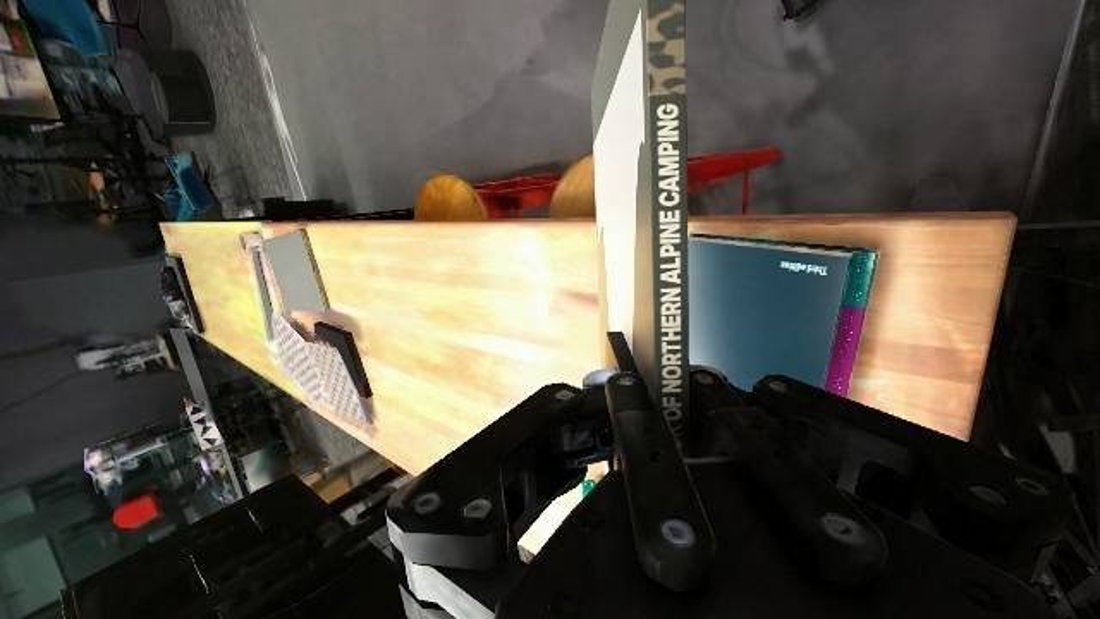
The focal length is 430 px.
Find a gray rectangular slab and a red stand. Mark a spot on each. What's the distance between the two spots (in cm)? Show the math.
Gray rectangular slab: pixel (293, 269), depth ≈ 113.9 cm
Red stand: pixel (739, 164), depth ≈ 101.1 cm
Gap across the image ≈ 114.0 cm
Depth gap = 113.9 - 101.1 = 12.8 cm
Total distance = sqrt(gap across the image^2 + depth gap^2) = sqrt(114.0^2 + 12.8^2) = 114.7 cm
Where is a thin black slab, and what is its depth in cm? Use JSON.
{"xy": [336, 334], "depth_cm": 105.6}
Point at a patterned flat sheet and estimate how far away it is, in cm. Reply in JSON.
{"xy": [342, 394], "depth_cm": 112.6}
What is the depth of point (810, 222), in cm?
37.4
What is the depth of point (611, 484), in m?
0.09
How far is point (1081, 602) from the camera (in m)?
0.68
